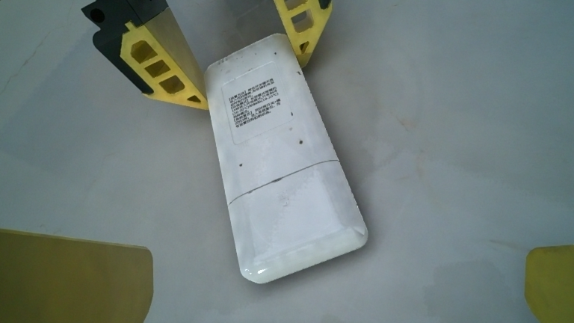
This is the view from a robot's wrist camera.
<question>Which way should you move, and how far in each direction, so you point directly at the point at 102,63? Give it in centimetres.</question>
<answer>left 17 and up 9</answer>
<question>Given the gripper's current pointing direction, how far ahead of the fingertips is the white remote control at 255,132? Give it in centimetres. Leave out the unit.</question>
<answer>8</answer>
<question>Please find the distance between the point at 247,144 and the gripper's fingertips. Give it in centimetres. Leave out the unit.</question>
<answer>9</answer>
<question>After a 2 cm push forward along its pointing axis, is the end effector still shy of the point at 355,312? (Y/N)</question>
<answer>Y</answer>
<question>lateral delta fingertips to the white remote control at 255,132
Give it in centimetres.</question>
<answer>left 3</answer>
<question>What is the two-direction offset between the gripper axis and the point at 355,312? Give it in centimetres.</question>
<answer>right 1 and down 3</answer>
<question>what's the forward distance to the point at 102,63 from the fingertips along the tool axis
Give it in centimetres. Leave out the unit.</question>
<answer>22</answer>
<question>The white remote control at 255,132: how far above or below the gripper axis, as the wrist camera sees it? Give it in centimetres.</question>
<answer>up 4</answer>
